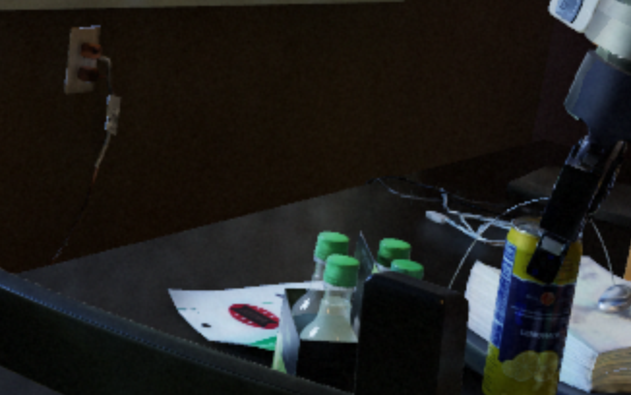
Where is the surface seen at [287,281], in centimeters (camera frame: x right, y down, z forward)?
(-3.2, 9.3, 137.9)

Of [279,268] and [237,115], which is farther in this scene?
[237,115]

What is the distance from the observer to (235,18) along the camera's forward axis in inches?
94.93

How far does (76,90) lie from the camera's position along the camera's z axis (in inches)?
81.55

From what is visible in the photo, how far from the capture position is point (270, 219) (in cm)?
159.8

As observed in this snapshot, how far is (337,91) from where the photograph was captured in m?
2.82

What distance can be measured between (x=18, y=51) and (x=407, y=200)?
66.4cm

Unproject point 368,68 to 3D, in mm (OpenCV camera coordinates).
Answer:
(125, -304, 2917)

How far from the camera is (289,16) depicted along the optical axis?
257.2 cm

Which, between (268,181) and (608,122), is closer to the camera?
(608,122)

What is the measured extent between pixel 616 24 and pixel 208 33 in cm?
153.6

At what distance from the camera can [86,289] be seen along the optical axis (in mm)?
1251

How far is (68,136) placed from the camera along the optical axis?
2.10m

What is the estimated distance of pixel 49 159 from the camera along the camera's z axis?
2069 millimetres

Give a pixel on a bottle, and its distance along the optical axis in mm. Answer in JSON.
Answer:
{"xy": [335, 322], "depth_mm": 942}

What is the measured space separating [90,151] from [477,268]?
1097 mm

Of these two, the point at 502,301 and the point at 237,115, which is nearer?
the point at 502,301

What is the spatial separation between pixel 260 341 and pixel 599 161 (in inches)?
16.29
